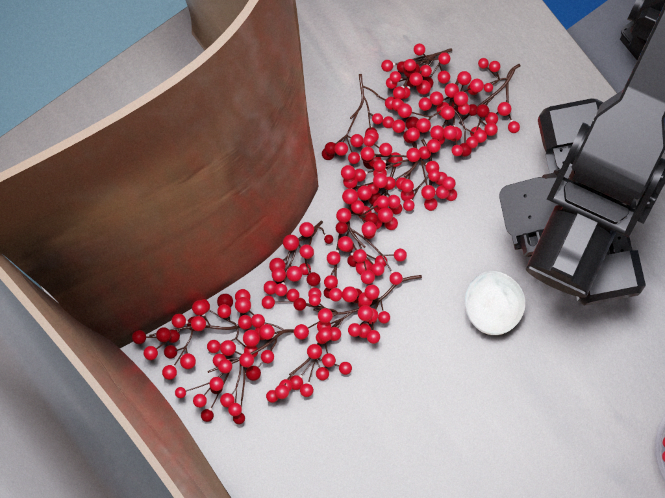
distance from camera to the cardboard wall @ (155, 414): 1.38 m
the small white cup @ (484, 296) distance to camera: 1.59 m
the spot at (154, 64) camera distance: 1.67 m
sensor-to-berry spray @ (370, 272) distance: 1.58 m
